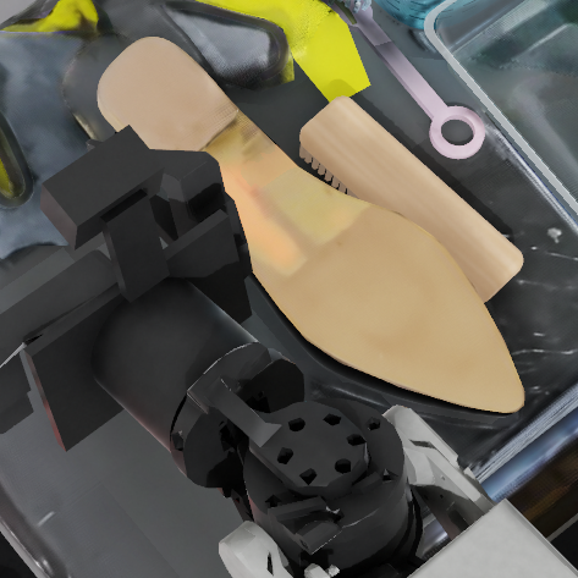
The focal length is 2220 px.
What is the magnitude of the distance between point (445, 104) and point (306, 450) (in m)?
0.437

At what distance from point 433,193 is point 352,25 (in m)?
0.121

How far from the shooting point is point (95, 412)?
3.050 ft

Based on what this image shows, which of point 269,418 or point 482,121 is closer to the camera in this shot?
point 269,418

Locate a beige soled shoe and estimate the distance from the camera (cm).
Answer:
(401, 289), 113.6 cm

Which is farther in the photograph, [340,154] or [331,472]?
[340,154]

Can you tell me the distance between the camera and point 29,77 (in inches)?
47.08

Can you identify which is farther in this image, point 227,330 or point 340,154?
point 340,154

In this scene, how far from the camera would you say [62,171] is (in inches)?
33.24

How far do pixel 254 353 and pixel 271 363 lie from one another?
1.5 cm

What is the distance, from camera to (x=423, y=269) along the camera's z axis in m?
1.140

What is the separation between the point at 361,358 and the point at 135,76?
18.9 cm

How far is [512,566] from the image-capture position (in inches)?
32.20

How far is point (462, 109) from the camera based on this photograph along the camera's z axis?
1.224 metres

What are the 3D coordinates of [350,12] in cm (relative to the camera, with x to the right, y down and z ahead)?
(3.4, -15.4, 124.2)

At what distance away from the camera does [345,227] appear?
3.750 ft

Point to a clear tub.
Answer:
(573, 53)

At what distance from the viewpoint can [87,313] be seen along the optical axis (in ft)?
2.927

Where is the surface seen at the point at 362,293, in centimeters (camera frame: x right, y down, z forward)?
(3.7, 0.3, 113.2)
